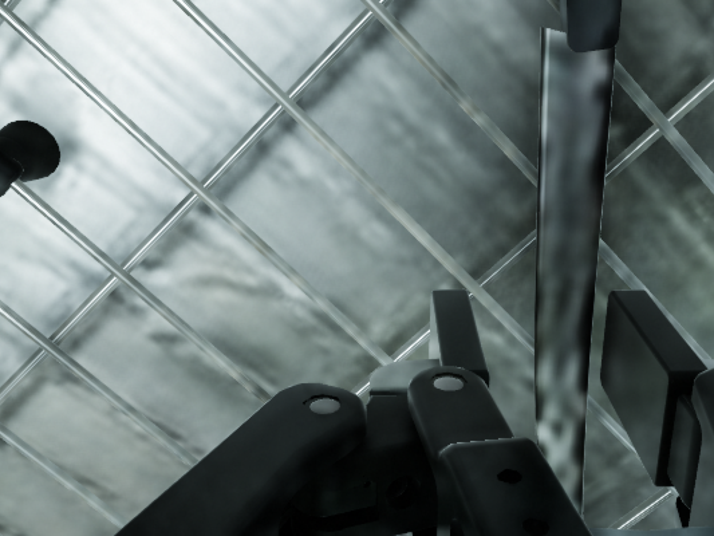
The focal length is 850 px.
Between the metal utensil at 569,194 and the sink grid at 30,142, what's closest to the camera?

Going with the metal utensil.

Between point 490,327 and point 335,35, what's closest to the camera?

Going with point 335,35.

Between point 381,436 and point 70,130, what's closest to the camera?

Going with point 381,436.

Between point 391,509 and point 91,165, what's closest to the camera?

Going with point 391,509.

For the log: distance between point 381,436 and the sink grid at 30,142?

Around 4.6 inches, point to point.

From where this photo was taken, how far away is point 691,24?

7.3 inches, roughly.

Find the real distance, not the image one, between the metal utensil at 569,194 and point 70,130.

4.5 inches or so.

Estimate the true distance between point 91,165 and point 490,327.

About 4.2 inches apart.

